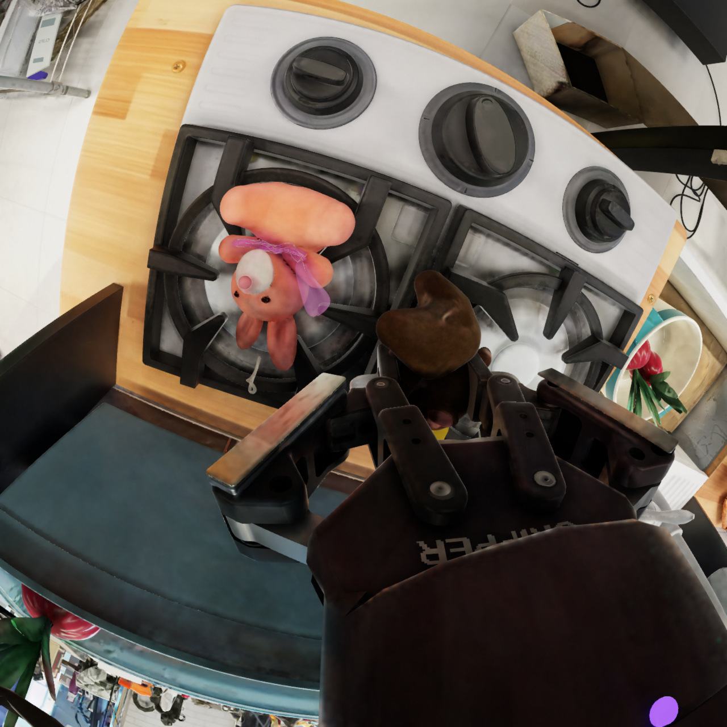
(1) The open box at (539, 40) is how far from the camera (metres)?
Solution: Approximately 0.434 m.
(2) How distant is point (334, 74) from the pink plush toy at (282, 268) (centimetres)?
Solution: Approximately 8.7 cm.
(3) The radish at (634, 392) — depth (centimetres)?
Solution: Approximately 27.4 cm.
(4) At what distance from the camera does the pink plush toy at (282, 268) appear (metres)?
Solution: Approximately 0.141 m.
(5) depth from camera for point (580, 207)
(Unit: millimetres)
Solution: Approximately 151 mm.
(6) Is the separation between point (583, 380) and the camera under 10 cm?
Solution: No.
